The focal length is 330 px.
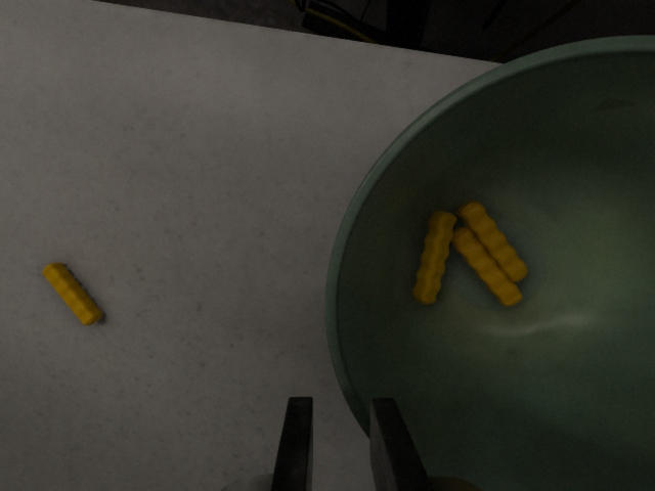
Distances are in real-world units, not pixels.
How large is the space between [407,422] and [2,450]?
13.65 inches

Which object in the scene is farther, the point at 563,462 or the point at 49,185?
the point at 49,185

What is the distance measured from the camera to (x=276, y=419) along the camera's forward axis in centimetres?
22.5

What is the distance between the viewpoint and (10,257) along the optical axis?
0.788ft

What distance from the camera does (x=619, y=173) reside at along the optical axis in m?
0.14

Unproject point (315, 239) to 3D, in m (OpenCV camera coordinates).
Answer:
(-0.007, -0.003, 0.202)

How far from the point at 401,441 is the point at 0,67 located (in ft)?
1.06

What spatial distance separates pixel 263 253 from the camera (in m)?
0.21

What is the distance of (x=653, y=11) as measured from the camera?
0.87m

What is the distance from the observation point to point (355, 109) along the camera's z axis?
0.19 metres

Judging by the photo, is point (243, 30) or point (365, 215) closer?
point (365, 215)

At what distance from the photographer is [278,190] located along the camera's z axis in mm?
201

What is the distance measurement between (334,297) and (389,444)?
0.05m

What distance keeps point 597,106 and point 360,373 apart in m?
0.13

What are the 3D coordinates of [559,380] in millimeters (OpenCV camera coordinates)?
(117, 68, 165)

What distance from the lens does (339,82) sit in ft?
0.61

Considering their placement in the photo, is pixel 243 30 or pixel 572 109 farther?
pixel 243 30

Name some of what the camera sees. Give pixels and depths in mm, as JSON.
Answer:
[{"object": "yellow crinkle-cut stick", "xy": [425, 280], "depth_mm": 172}]
